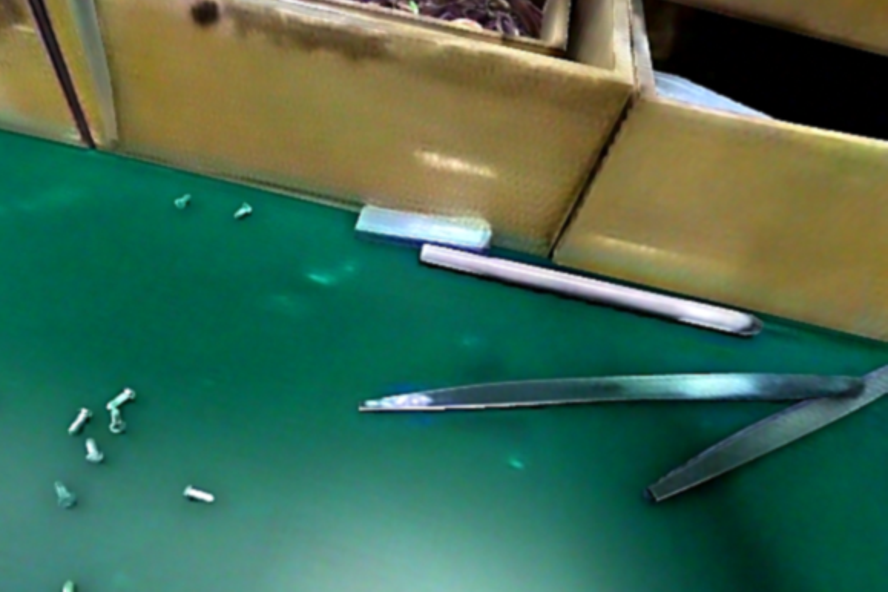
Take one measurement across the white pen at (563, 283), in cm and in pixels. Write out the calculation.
Real size ~ 12.2 cm
Edge pixels: (422, 252), (761, 327)
Apparent size = sqrt((761 - 422)**2 + (327 - 252)**2) = 347 px
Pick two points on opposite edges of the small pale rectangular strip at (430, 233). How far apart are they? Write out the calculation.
Real size ~ 5.2 cm
Edge pixels: (357, 221), (490, 243)
Apparent size = sqrt((490 - 357)**2 + (243 - 221)**2) = 135 px
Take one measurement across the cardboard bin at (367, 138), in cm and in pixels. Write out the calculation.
Real size ~ 20.3 cm
Edge pixels: (83, 112), (620, 112)
Apparent size = 620 - 83 = 537 px
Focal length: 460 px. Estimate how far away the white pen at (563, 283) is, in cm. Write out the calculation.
Distance from the camera = focal length * real size / apparent size = 460 * 12.2 / 347 = 16.2 cm
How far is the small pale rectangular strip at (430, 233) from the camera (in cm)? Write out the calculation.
Distance from the camera = focal length * real size / apparent size = 460 * 5.2 / 135 = 17.7 cm
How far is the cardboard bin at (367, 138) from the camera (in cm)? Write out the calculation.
Distance from the camera = focal length * real size / apparent size = 460 * 20.3 / 537 = 17.4 cm
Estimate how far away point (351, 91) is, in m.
0.16
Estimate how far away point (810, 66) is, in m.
0.28
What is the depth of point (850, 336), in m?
0.17
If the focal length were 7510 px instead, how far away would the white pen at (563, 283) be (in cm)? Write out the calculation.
Distance from the camera = focal length * real size / apparent size = 7510 * 12.2 / 347 = 264.0 cm
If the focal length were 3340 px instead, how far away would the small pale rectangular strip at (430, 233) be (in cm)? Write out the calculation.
Distance from the camera = focal length * real size / apparent size = 3340 * 5.2 / 135 = 128.7 cm
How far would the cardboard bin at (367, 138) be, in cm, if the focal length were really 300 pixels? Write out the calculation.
Distance from the camera = focal length * real size / apparent size = 300 * 20.3 / 537 = 11.3 cm
